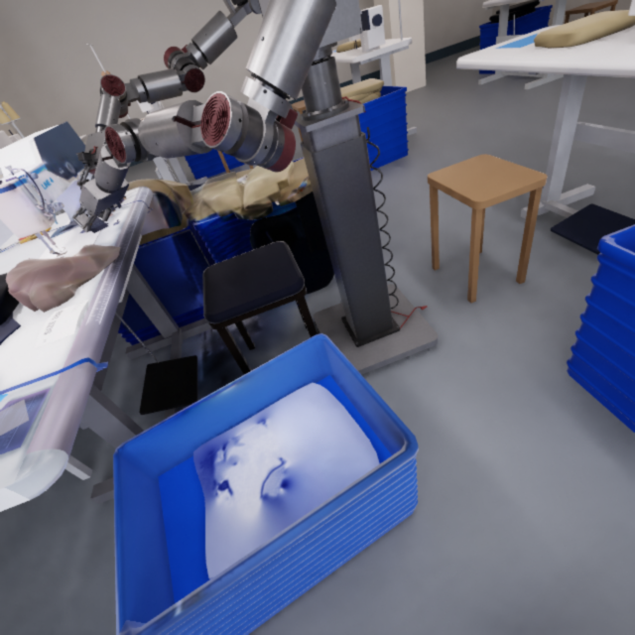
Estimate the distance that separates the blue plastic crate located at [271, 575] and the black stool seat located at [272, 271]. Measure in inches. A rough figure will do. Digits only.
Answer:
34
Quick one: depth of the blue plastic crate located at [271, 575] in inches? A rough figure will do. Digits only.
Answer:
28
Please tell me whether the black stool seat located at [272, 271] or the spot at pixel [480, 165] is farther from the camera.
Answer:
spot at pixel [480, 165]
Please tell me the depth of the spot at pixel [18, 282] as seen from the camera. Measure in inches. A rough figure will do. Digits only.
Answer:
29
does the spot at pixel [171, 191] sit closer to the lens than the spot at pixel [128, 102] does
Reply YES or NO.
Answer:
NO
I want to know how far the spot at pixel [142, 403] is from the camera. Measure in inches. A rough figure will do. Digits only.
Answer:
54
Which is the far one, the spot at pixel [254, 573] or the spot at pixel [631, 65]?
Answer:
spot at pixel [631, 65]
